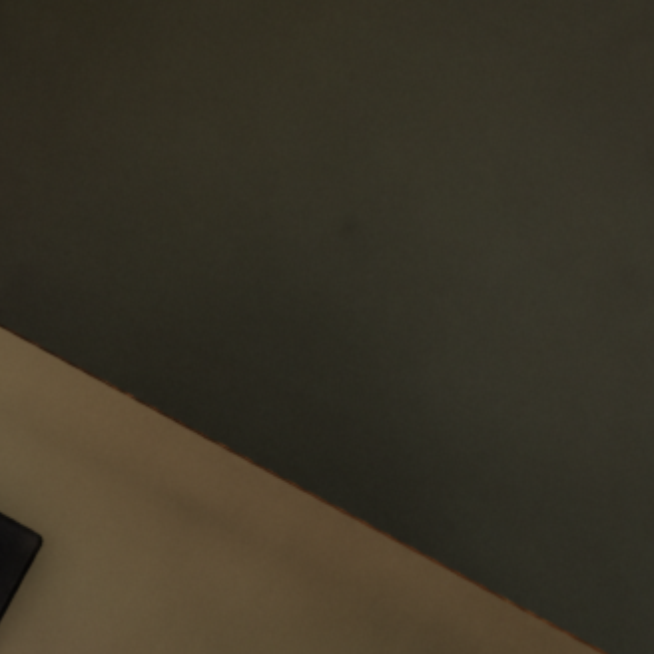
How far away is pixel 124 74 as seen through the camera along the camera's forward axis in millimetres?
990

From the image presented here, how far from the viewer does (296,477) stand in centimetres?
90.5

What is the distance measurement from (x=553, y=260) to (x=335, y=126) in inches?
7.50

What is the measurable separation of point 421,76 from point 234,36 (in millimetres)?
151

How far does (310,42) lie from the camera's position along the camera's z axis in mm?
976

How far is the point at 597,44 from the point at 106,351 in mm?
428

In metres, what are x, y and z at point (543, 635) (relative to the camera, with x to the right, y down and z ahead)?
(0.021, 0.030, 0.127)

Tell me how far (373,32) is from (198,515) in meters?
0.873

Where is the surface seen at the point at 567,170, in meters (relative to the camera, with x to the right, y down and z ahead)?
(0.175, -0.114, 0.927)

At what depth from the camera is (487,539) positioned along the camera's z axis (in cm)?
87.9

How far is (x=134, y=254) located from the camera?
0.957 m

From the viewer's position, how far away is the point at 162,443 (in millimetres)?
136

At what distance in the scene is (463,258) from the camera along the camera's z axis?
923 mm

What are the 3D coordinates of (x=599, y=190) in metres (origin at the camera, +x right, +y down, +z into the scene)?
(0.196, -0.098, 0.921)

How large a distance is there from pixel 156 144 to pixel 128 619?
2.836 feet

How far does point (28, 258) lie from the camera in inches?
38.06

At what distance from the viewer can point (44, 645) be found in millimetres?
133

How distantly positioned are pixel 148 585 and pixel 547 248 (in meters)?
0.807
